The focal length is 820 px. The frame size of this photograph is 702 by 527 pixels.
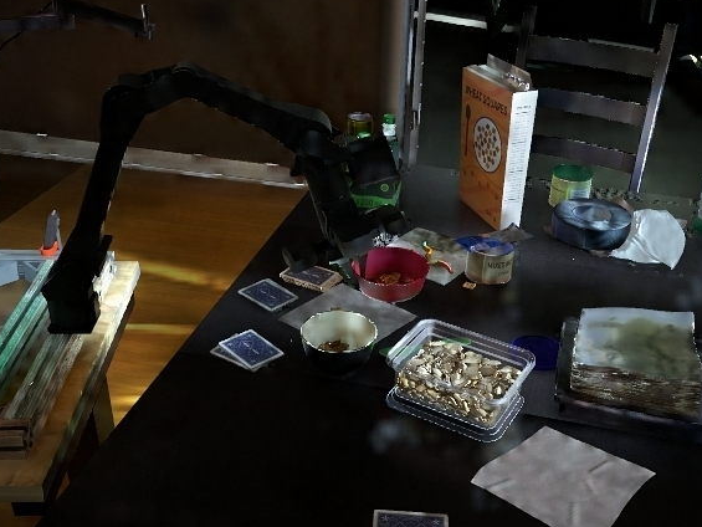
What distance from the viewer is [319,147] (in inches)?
43.99

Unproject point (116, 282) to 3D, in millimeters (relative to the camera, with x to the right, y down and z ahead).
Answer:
(-419, 34, 1463)

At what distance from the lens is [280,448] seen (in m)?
1.07

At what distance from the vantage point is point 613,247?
5.208ft

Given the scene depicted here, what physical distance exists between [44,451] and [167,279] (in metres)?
1.90

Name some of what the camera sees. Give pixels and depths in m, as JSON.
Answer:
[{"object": "chair", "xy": [601, 60], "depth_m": 2.156}, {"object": "white napkin", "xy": [590, 475], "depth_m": 1.034}, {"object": "orange box", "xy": [501, 132], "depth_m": 1.570}, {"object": "pink bowl", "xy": [394, 261], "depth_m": 1.315}]

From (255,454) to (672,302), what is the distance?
80.1 centimetres

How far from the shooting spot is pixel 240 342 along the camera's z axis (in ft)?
4.19

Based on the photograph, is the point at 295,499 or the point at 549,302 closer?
the point at 295,499

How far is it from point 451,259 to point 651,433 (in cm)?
54.1

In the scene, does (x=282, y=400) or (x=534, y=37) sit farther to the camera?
(x=534, y=37)

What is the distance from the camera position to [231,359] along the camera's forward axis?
123.9 cm

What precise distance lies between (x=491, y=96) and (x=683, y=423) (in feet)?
2.48

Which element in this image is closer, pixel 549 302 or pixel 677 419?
pixel 677 419

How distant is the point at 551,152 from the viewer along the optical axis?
7.492ft

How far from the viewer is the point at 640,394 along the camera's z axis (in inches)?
43.52

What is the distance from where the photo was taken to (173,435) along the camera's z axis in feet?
3.57

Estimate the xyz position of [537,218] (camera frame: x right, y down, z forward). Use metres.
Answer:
(0.396, -0.096, 1.721)
